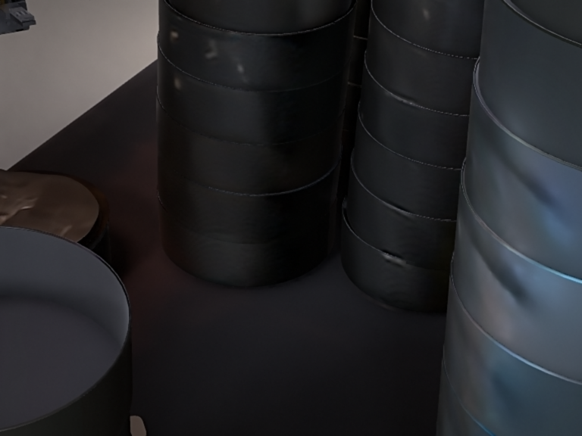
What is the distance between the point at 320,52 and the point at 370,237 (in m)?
0.171

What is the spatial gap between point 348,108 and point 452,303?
2.262 ft

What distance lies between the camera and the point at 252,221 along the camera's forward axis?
1.143 metres

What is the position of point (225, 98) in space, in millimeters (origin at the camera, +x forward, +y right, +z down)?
(1074, -52, -94)

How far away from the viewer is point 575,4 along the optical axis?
1.600 feet

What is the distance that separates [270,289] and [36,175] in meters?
0.235

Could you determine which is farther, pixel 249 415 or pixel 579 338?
pixel 249 415

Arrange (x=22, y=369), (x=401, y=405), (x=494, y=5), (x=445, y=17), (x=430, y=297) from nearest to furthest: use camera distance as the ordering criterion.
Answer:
1. (x=494, y=5)
2. (x=22, y=369)
3. (x=445, y=17)
4. (x=401, y=405)
5. (x=430, y=297)

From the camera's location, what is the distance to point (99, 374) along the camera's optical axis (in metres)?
0.705

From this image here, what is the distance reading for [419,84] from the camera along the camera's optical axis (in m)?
1.039

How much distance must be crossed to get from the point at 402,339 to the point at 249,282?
14.4cm

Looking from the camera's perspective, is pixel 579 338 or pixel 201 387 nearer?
pixel 579 338

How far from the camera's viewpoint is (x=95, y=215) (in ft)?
3.819

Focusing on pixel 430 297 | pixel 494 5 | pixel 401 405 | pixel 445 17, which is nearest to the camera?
pixel 494 5

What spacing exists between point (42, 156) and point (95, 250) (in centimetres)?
24.9

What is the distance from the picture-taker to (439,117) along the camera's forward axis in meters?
1.046

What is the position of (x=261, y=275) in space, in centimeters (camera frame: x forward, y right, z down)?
(117.9, -2.5, 5.0)

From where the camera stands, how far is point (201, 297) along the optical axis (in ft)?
3.866

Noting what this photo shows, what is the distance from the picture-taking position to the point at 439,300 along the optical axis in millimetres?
1152

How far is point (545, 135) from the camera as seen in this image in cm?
52.0

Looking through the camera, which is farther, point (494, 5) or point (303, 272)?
point (303, 272)

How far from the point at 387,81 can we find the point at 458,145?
7.5 cm

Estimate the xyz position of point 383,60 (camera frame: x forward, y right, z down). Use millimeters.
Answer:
(1058, 72, -122)
